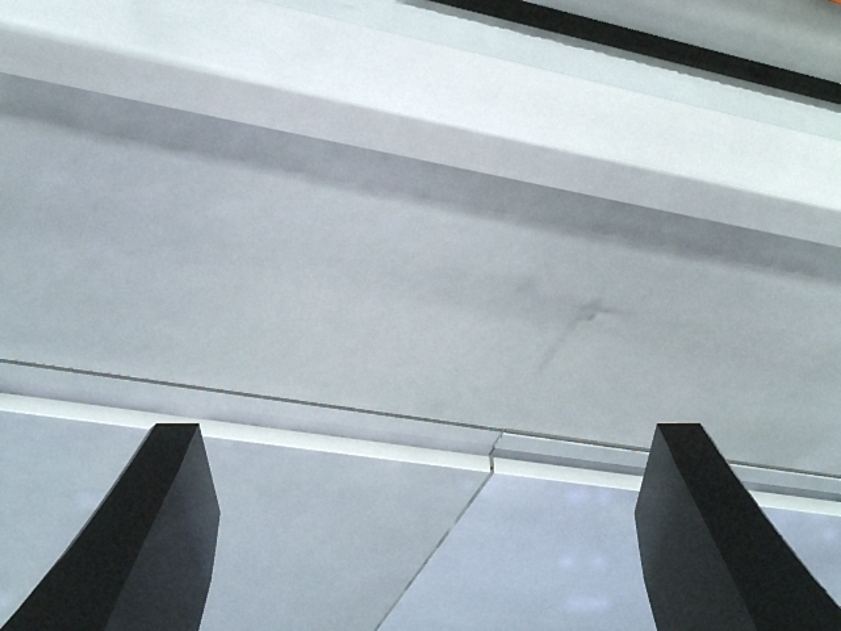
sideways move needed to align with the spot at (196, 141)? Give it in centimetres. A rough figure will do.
9 to the left
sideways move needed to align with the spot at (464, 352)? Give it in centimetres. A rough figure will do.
2 to the right
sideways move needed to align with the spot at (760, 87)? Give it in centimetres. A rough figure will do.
14 to the right
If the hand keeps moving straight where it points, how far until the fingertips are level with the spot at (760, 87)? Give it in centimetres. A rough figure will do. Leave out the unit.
27
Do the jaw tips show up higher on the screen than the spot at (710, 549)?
yes
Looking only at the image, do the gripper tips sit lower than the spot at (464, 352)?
yes
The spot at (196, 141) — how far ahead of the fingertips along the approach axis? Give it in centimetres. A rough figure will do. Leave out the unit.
22
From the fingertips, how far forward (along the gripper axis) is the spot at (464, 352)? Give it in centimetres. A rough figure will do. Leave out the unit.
25
